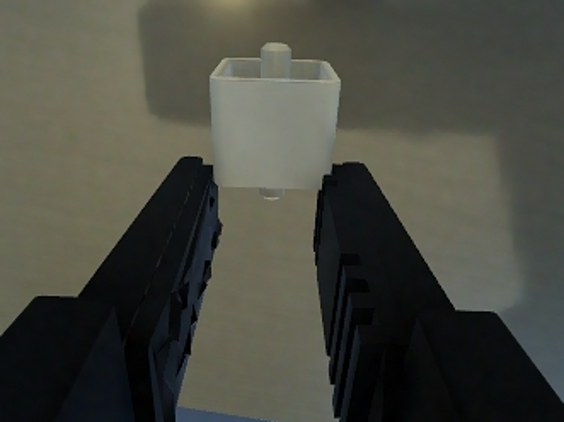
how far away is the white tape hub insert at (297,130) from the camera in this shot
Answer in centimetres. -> 5.6 centimeters.
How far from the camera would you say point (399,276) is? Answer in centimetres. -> 4.1 centimeters.
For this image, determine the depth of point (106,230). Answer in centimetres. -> 20.8 centimeters.
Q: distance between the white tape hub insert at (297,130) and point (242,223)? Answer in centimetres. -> 15.3 centimeters.
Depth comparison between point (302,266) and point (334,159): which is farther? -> Point (302,266).
